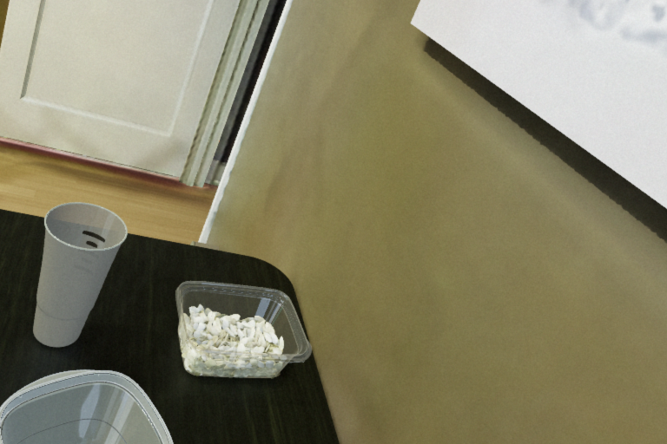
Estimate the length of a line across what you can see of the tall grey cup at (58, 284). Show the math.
Real size ≈ 18.3 cm
Opposite edges: (34, 335), (96, 204)
Apparent size = √((96 − 34)² + (335 − 204)²) = 145 px
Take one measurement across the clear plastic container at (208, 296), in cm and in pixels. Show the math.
Real size ≈ 13.6 cm
Opposite edges: (241, 377), (244, 285)
Apparent size = √((244 − 241)² + (377 − 285)²) = 92 px
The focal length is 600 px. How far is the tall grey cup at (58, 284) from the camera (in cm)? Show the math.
Distance = focal length × real size / apparent size = 600 × 18.3 / 145 = 75.7 cm
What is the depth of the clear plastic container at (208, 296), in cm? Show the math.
Distance = focal length × real size / apparent size = 600 × 13.6 / 92 = 88.7 cm
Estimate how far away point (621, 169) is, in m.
0.46
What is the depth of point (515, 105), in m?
0.65
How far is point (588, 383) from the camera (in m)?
0.48
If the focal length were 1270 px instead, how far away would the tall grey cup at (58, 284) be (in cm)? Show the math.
Distance = focal length × real size / apparent size = 1270 × 18.3 / 145 = 160.3 cm
